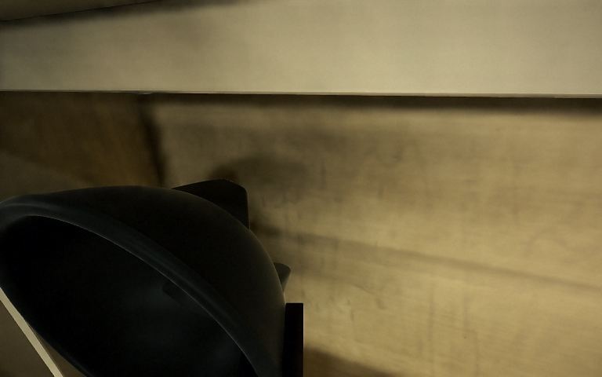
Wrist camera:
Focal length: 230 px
- Can you see whether point (555, 238) or point (143, 214) is farther from the camera? Reply in plain English.
- Between point (555, 238) and point (143, 214), the more distant from the lens is point (555, 238).
- what is distance between point (143, 214) and point (555, 238)
Reply in plain English.
- A straight line from point (143, 214) to point (555, 238) would be 6.7 in long.
- how much farther is point (162, 305) compared to point (217, 58)
Reply in plain English.
- Relative to the camera, point (162, 305) is deeper than point (217, 58) by 4.0 in.
